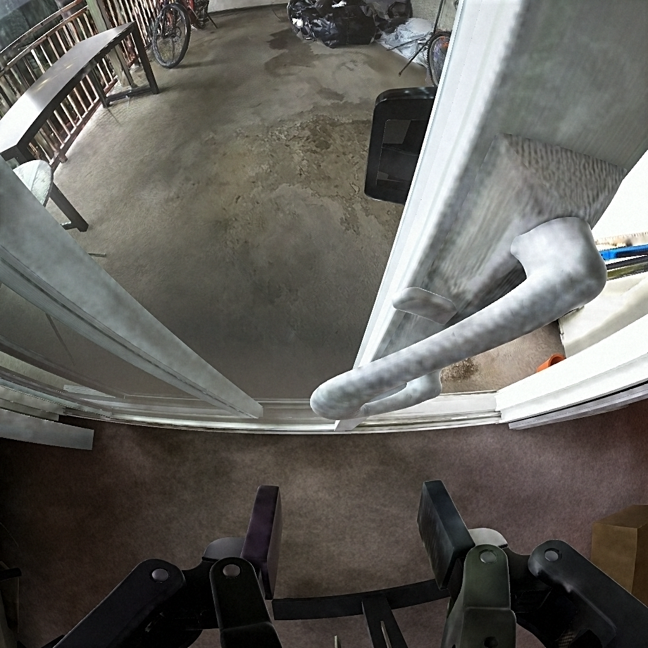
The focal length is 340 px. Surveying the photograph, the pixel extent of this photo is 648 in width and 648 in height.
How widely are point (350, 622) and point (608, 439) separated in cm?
129.2

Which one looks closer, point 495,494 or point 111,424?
point 495,494

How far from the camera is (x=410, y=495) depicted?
1018 mm

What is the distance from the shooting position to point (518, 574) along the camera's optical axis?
6.2 cm

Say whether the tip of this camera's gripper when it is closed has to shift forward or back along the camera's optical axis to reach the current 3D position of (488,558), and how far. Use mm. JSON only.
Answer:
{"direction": "back", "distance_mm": 50}

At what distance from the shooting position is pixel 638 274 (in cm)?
80.7

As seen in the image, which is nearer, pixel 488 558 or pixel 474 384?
pixel 488 558

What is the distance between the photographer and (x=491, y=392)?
113.4cm

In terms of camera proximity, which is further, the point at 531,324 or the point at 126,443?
the point at 126,443

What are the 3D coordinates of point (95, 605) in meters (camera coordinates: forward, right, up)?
(0.801, -0.940, -1.160)

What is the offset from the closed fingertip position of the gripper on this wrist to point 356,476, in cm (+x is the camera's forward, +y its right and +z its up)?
(93.2, 9.9, -44.4)

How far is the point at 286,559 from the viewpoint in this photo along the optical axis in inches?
36.92

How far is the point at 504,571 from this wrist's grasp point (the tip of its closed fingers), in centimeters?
6.6

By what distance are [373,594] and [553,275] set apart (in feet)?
3.776

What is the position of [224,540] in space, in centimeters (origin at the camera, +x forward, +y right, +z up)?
(8.3, -3.0, -6.5)

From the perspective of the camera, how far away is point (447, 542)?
0.265 feet

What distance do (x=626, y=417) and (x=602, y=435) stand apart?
0.201 meters

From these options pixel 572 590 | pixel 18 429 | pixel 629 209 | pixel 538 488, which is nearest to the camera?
pixel 572 590

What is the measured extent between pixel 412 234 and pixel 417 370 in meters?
0.064

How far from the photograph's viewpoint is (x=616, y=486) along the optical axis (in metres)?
0.960

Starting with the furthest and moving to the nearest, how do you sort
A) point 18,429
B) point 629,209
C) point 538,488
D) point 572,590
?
point 538,488 > point 629,209 > point 18,429 > point 572,590

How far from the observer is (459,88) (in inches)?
2.55

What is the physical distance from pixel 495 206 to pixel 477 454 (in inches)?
47.88

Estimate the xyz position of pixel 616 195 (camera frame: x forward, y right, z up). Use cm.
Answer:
(86.6, 110.9, 48.7)

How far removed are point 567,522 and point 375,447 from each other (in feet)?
2.952

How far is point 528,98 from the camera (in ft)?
0.167

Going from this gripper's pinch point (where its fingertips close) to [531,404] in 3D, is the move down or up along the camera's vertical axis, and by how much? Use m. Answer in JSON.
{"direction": "down", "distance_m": 0.189}
